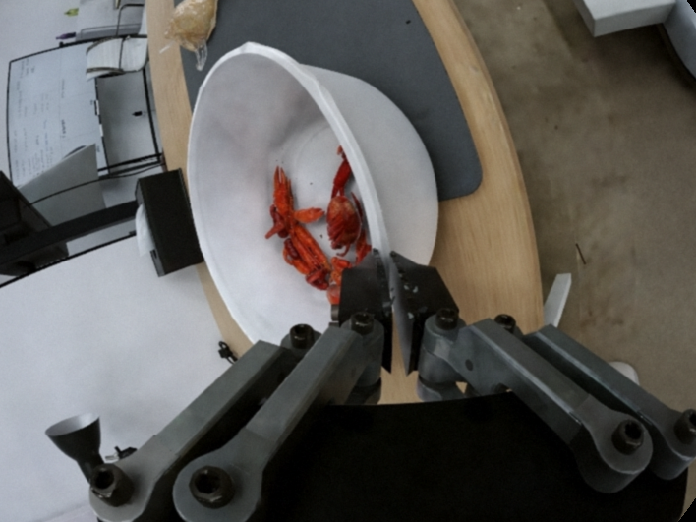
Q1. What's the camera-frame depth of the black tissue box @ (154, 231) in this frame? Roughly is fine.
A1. 19 inches.

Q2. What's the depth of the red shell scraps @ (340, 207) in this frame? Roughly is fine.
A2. 8 inches.

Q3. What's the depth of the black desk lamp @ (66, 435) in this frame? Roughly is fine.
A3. 10 inches.

